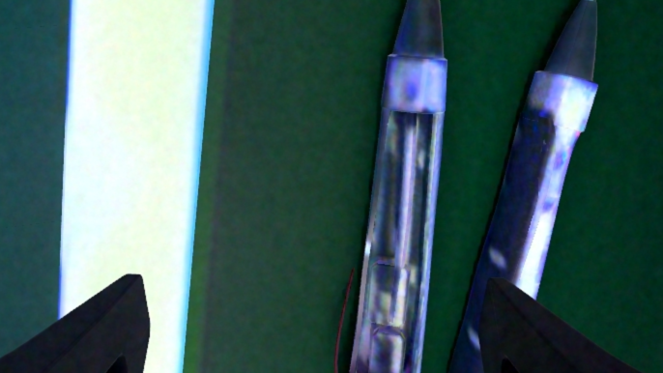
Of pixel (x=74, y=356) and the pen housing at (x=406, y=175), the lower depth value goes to pixel (x=74, y=356).
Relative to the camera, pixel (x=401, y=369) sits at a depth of 23.6 cm.
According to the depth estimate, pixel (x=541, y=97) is 22.7 cm from the camera.
